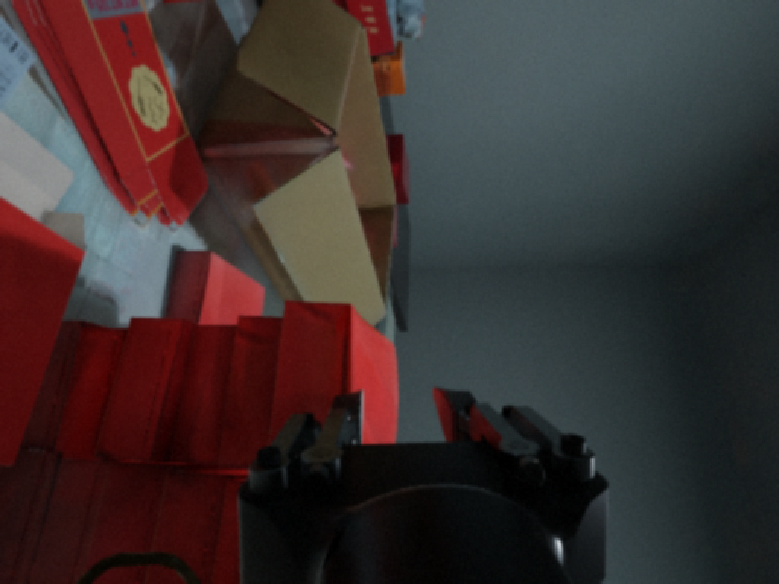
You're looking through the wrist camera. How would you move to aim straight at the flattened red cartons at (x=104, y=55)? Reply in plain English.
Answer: Move 0.260 m to the left and 0.257 m up to align with the flattened red cartons at (x=104, y=55).
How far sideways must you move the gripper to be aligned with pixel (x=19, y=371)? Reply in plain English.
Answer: Should be 0.241 m to the left.
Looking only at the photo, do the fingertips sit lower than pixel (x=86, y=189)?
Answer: Yes.
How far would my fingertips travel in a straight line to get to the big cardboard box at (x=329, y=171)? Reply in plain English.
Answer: I'd put it at 0.388 m.
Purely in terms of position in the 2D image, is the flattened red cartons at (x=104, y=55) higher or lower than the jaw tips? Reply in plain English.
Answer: In the 2D image, the flattened red cartons at (x=104, y=55) appears higher than the jaw tips.
